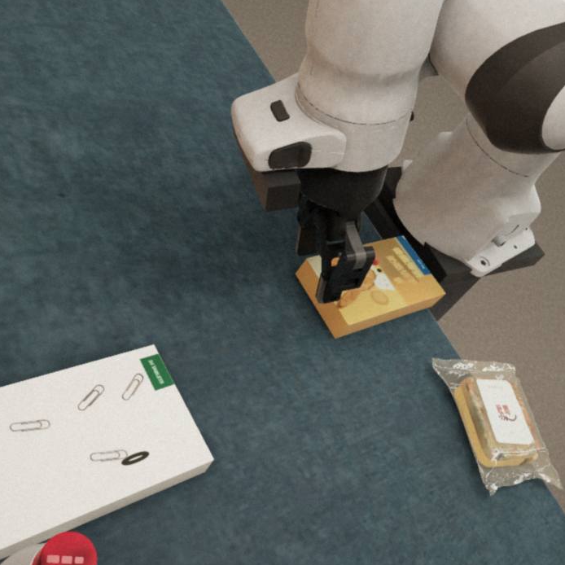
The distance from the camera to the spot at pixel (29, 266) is 0.692 m.
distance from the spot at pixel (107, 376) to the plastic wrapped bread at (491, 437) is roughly 0.376 m
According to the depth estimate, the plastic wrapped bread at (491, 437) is 0.763 m from the camera.
